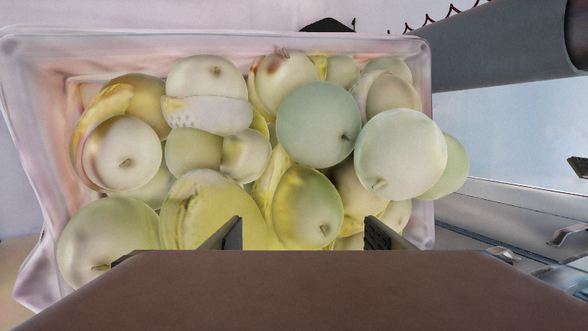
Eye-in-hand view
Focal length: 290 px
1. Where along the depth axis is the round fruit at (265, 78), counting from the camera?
The round fruit at (265, 78) sits about 33.8 cm away.
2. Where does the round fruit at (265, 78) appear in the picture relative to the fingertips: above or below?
In the picture, the round fruit at (265, 78) is above the fingertips.
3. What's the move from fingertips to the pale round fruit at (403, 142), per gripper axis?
Approximately 9.8 cm right, 6.5 cm up and 7.8 cm forward.
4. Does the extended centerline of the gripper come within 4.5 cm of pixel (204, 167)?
No.
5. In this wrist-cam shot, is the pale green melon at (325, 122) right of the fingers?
Yes.
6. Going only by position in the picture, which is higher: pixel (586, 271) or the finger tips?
In the picture, the finger tips appear higher than pixel (586, 271).
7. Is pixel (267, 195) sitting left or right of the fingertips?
Hmm, left.
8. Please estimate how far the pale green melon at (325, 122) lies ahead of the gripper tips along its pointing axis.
10.2 cm.
